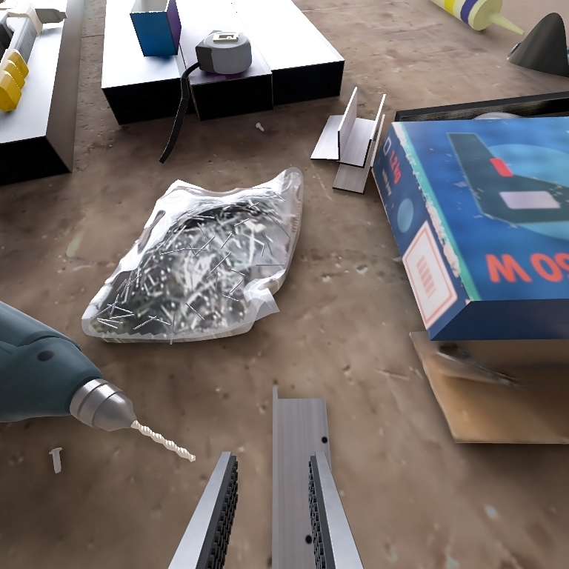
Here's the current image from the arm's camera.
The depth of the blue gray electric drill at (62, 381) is 6 inches.
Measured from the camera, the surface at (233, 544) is 6 inches away.
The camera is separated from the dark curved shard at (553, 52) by 16 inches.
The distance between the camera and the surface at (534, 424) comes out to 7 inches.
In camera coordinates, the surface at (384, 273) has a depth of 10 inches.
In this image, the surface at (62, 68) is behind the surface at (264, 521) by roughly 9 inches.
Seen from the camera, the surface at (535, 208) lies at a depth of 8 inches.
